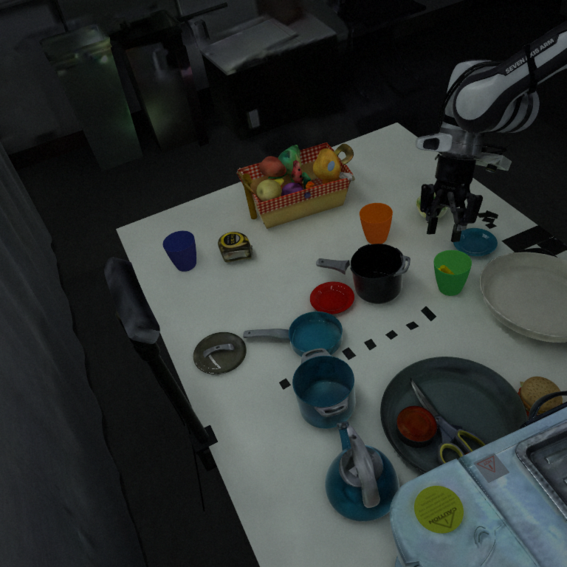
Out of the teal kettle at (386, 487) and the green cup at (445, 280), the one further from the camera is the green cup.
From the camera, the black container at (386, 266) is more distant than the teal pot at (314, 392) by 0.2 metres.
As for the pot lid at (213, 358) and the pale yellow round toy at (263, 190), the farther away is the pale yellow round toy.
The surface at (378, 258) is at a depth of 1.3 metres.
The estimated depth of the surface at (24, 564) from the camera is 0.8 metres.
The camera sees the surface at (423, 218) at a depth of 1.5 metres.
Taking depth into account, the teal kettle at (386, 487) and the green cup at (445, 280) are 0.5 metres apart.
